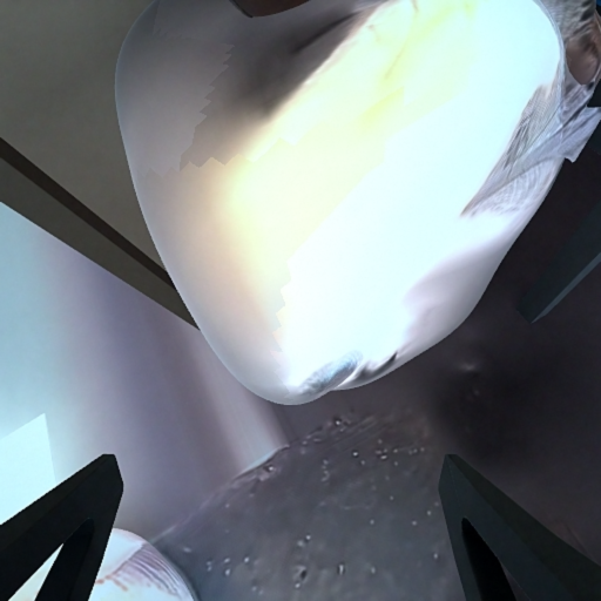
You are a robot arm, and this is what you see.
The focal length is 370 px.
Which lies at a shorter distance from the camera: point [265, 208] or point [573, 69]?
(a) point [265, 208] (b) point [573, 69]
a
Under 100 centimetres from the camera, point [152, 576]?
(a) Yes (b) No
a
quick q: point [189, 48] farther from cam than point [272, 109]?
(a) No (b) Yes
b
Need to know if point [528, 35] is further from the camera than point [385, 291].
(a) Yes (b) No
b
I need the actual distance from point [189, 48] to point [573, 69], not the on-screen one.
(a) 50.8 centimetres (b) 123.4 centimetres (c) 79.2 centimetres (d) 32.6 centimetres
d
